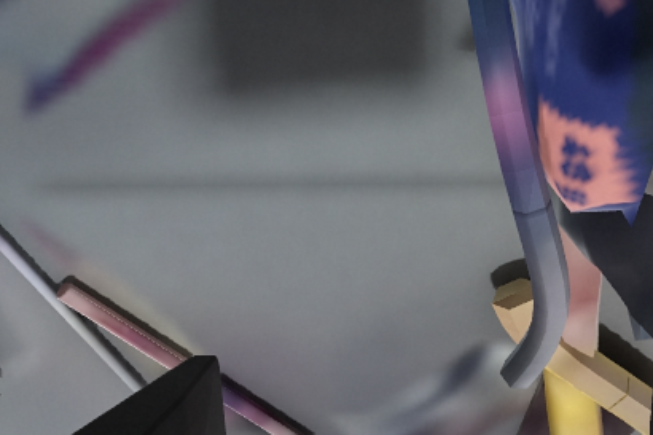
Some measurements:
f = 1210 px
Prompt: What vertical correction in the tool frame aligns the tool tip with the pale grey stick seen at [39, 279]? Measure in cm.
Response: down by 4.4 cm

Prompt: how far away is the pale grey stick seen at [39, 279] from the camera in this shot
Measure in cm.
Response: 23.9 cm

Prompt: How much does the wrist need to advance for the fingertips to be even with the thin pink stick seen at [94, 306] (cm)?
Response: 9.7 cm

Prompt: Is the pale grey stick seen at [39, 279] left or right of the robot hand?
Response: left

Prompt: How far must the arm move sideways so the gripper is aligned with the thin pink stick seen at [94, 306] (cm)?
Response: left by 7.0 cm

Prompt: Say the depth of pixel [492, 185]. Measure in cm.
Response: 24.3 cm

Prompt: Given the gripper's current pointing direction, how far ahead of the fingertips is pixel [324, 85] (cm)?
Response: 9.7 cm

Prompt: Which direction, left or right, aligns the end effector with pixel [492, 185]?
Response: right

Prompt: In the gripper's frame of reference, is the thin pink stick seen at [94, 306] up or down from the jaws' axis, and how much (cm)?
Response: down by 5.1 cm

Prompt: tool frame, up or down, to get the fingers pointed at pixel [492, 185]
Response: down

